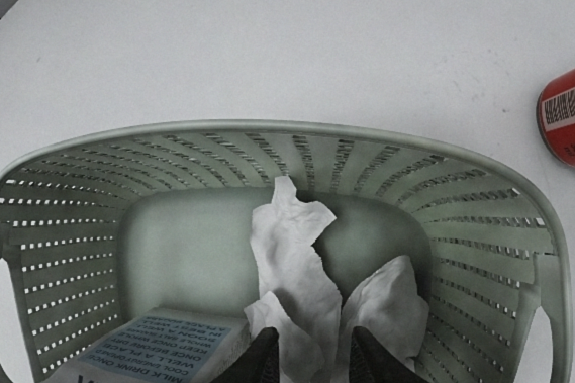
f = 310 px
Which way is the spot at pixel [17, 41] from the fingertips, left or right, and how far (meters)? left by 0.284
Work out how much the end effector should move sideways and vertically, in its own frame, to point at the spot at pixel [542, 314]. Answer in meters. right by 0.147, then down by 0.017
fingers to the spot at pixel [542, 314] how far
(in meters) 0.152
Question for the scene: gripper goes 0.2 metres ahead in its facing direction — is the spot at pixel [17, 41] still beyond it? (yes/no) no
